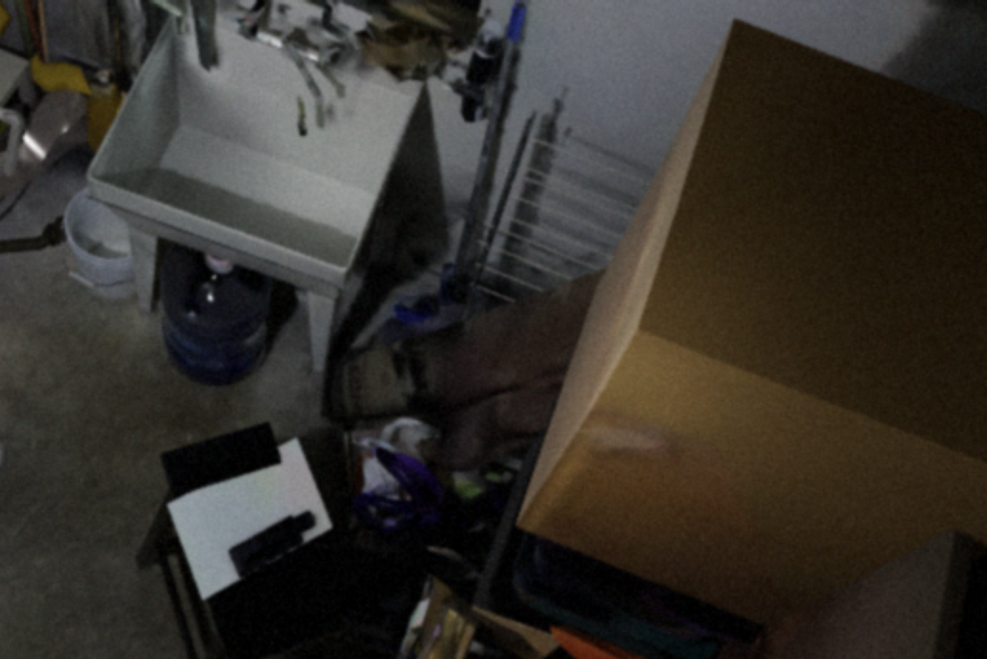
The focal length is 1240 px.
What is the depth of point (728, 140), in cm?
155.4
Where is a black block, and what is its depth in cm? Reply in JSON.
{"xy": [266, 552], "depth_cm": 245.4}
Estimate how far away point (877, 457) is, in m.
1.489
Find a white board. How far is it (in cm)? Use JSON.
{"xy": [224, 505], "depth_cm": 249.2}
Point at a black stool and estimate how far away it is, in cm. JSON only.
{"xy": [302, 610], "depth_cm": 242.4}
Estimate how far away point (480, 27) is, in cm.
258.4
